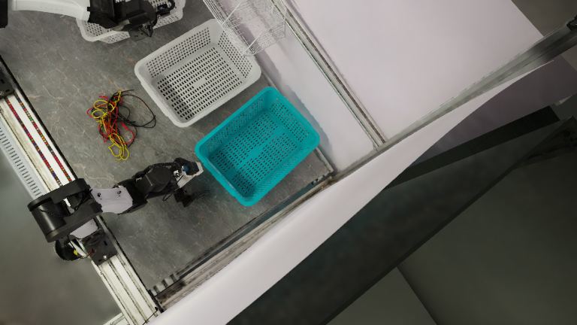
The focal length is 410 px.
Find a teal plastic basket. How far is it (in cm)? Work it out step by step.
Location: (260, 191)
Edges: (217, 181), (296, 109)
Size in the image = √((296 - 217)² + (181 - 109)²) = 107 px
True size ≈ 35.9 cm
Distance from the camera = focal length · true size / size in the image = 410 · 35.9 / 107 = 137.6 cm
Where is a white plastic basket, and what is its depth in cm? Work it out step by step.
Location: (140, 71)
Edges: (176, 38), (220, 105)
Size in the image = √((220 - 176)² + (105 - 38)²) = 80 px
True size ≈ 27.2 cm
Distance from the camera = focal length · true size / size in the image = 410 · 27.2 / 80 = 139.4 cm
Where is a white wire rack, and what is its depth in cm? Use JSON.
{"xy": [272, 12], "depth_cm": 120.4}
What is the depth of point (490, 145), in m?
2.560
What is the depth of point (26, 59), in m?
1.360
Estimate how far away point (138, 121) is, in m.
1.388
